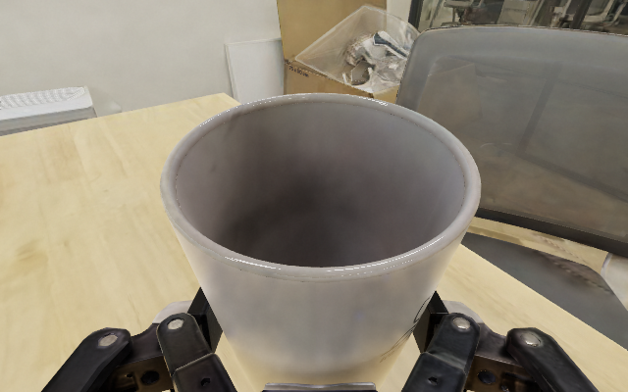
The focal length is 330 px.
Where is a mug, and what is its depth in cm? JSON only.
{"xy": [363, 182], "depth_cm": 13.6}
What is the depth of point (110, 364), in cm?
9.3
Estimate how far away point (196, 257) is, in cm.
7.1
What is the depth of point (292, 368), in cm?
9.1
